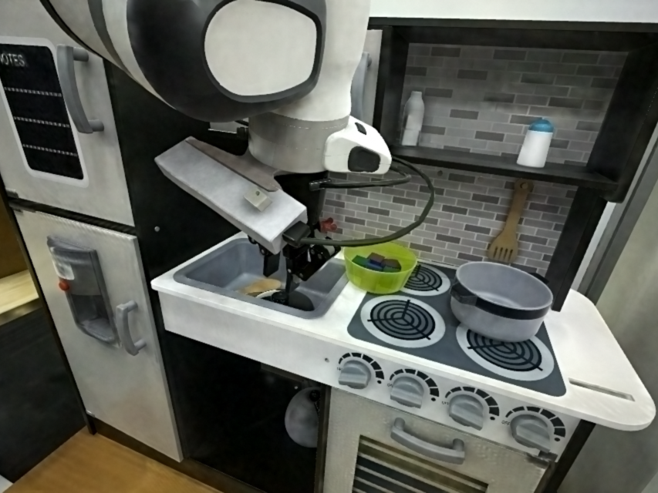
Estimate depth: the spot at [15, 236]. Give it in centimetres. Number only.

77.8

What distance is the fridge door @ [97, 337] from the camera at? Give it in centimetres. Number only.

63.1

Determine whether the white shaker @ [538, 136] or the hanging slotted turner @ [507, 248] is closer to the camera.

white shaker

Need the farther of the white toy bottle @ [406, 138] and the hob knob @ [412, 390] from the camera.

white toy bottle

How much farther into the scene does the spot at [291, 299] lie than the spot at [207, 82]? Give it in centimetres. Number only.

40.5

